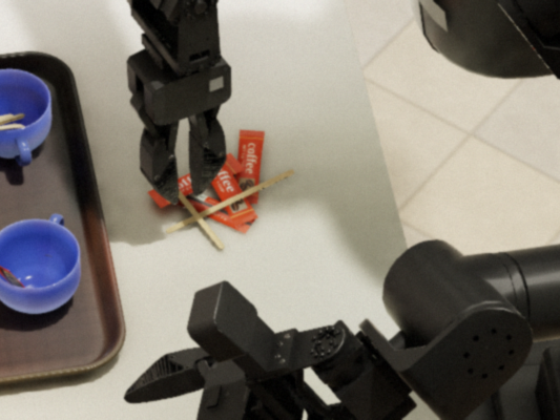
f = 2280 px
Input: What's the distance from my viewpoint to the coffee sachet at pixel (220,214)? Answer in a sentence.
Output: Seen from the camera, the coffee sachet at pixel (220,214) lies at a depth of 2.22 meters.
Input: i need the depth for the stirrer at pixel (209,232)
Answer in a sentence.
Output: The depth at the stirrer at pixel (209,232) is 2.20 meters.
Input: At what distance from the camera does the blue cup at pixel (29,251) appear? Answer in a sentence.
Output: The blue cup at pixel (29,251) sits 2.16 meters from the camera.
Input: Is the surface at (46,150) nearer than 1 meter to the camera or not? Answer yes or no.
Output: No.
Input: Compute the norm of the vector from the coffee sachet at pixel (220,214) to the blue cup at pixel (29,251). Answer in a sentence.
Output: The coffee sachet at pixel (220,214) and the blue cup at pixel (29,251) are 0.19 meters apart.
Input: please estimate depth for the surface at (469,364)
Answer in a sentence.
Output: From the lens, the surface at (469,364) is about 1.72 meters away.
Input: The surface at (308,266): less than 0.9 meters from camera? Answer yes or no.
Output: No.
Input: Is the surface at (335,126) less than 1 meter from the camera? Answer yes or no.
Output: No.
